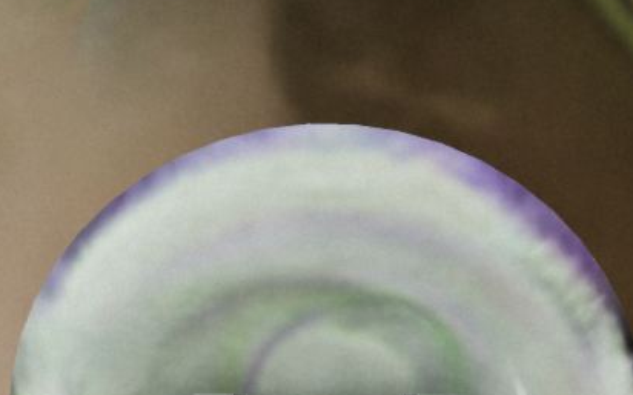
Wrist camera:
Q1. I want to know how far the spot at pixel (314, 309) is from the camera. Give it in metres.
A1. Roughly 0.143 m from the viewpoint.

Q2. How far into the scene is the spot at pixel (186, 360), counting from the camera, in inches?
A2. It's about 5.7 in away.

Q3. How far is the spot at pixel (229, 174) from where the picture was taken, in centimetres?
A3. Somewhere near 13.9 cm.

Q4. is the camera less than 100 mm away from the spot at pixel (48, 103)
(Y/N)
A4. N

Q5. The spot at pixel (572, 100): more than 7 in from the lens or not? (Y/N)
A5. Y

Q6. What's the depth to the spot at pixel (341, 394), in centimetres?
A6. Roughly 14.5 cm from the viewpoint.

